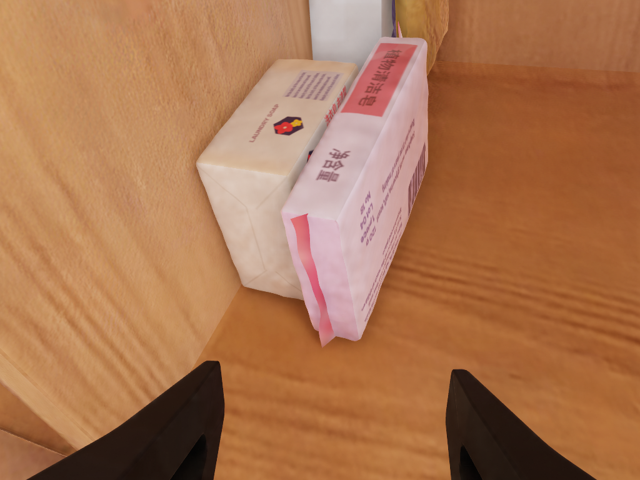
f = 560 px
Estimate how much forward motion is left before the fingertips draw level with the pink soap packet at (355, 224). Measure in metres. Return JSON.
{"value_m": 0.075}
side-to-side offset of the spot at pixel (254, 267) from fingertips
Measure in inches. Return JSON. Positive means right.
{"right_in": -1.4}
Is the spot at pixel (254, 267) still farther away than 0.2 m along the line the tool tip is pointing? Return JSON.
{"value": false}
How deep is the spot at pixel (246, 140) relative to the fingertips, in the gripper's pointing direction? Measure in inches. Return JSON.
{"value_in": 3.9}
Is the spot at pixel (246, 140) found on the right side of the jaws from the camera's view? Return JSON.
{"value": false}
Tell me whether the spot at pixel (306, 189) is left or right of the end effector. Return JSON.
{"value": "left"}
